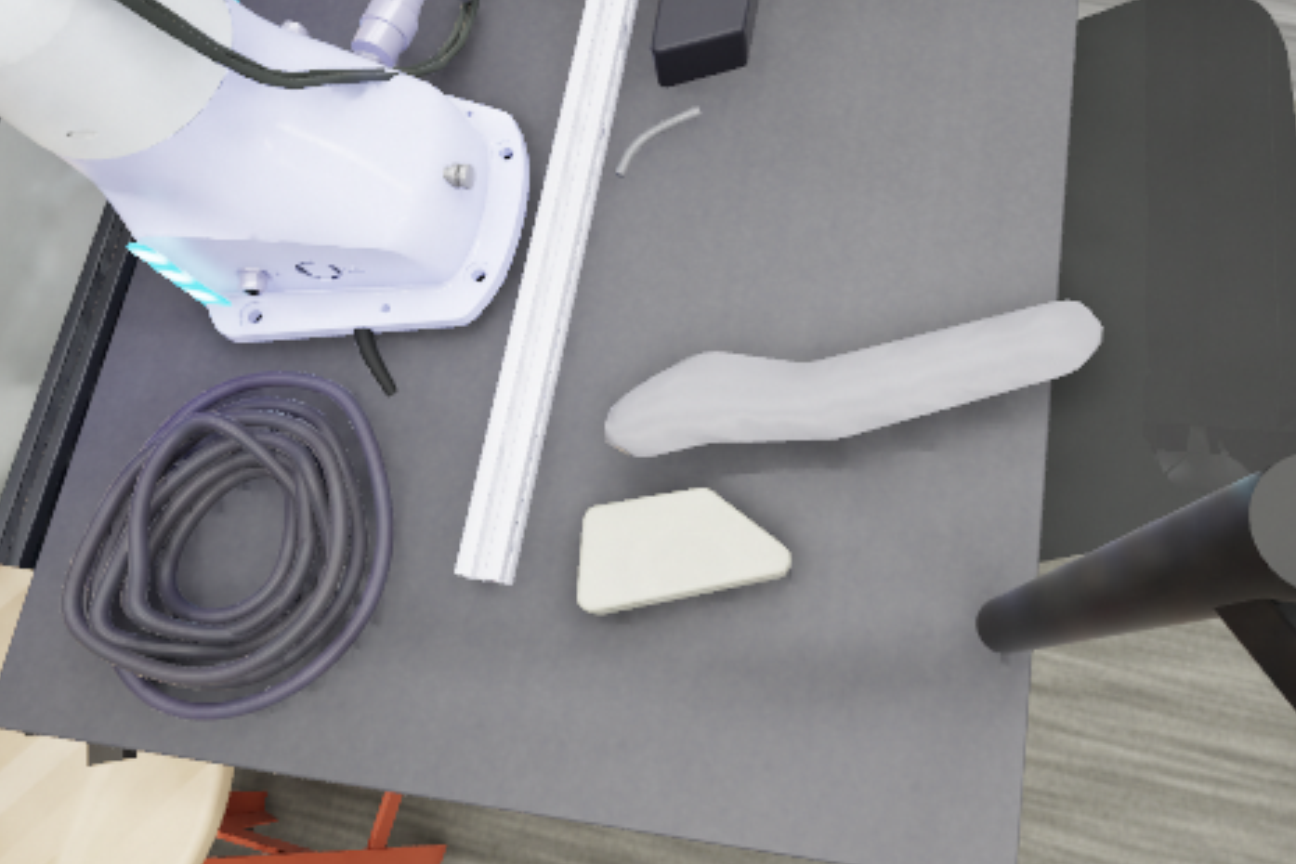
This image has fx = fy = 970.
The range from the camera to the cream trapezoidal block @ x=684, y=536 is 51.0 cm.
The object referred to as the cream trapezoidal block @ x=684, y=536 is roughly 9.6 cm long.
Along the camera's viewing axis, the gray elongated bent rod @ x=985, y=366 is 50.6 cm out.
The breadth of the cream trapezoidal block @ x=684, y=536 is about 5.5 cm.
